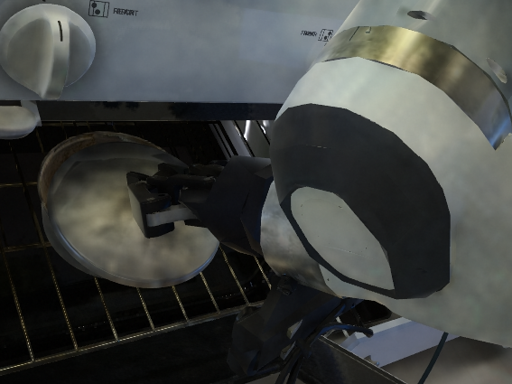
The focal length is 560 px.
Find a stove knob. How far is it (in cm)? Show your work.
Position in the image: (42, 45)
Edges: (13, 14), (78, 79)
Apparent size = √((78 - 13)² + (79 - 14)²) = 92 px
Actual size ≈ 5.4 cm
Depth = focal length × actual size / apparent size = 560 × 5.4 / 92 = 32.9 cm
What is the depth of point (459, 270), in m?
0.245
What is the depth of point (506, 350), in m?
1.667
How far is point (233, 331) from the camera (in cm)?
37.1
